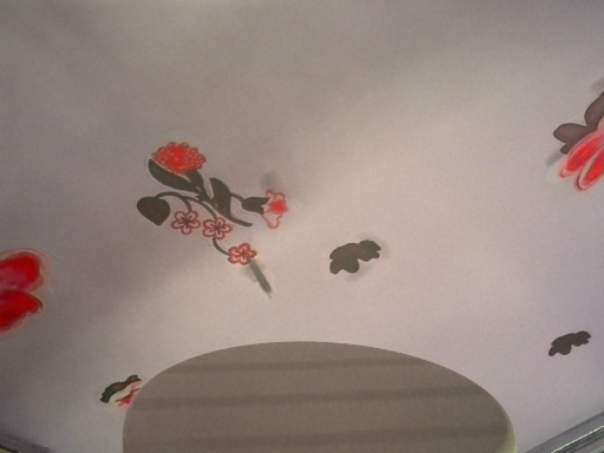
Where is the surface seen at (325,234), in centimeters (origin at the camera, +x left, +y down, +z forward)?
(-1.7, 0.6, 52.6)

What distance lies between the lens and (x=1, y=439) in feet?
1.951

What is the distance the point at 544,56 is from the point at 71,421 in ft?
1.578

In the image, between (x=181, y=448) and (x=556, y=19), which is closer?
(x=181, y=448)

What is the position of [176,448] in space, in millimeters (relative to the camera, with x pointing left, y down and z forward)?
(11, 20, 63)

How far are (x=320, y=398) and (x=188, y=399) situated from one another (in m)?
0.014

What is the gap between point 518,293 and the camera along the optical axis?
2.015 ft

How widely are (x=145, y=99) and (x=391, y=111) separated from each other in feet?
0.525

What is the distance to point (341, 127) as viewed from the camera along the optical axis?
0.467 m

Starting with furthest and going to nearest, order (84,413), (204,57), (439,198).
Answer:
(84,413) > (439,198) > (204,57)

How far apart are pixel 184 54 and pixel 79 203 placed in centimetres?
12.8

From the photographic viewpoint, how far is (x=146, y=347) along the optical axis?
1.860 ft

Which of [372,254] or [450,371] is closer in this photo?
[450,371]

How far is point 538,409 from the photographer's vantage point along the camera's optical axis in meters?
0.746

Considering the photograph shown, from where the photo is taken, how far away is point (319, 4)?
40.8cm

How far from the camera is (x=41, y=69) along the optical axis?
15.79 inches

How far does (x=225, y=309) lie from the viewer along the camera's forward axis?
0.557m

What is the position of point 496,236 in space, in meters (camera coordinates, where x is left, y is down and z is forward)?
(-0.156, 0.008, 0.563)

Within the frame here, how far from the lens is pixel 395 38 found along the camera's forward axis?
43.2 centimetres

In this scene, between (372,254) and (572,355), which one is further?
(572,355)

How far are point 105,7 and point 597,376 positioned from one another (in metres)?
0.604

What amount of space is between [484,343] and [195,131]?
1.174 ft

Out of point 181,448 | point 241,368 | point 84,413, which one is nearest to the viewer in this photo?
point 181,448
